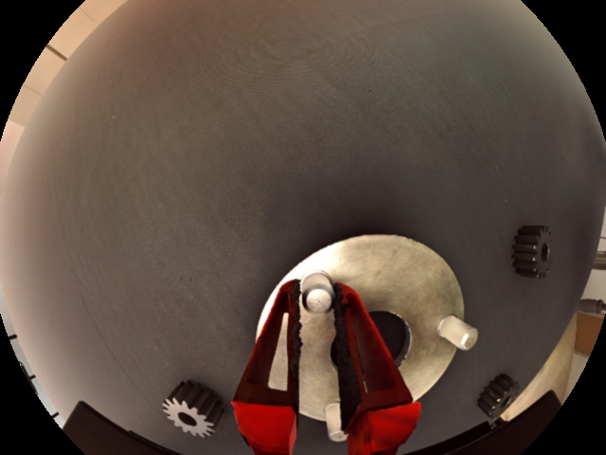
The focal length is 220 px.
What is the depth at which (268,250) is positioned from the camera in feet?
0.398

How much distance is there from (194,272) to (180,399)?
9.4cm

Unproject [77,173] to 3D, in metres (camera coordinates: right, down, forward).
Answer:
(-0.226, -0.054, 0.127)

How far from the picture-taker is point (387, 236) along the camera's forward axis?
0.366 feet

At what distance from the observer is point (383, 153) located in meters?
0.121

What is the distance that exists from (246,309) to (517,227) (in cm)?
21.8

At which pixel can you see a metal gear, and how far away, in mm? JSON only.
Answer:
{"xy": [531, 257], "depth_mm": 94}

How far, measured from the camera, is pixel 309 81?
12.4 centimetres

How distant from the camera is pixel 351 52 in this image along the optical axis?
124mm

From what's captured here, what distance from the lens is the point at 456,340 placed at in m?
0.089

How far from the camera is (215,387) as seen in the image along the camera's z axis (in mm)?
119

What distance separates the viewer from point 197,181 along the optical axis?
123mm

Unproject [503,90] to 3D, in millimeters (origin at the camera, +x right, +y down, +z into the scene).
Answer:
(205, -140, 120)

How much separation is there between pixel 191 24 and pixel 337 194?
22.9 cm

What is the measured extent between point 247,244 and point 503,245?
0.188 m
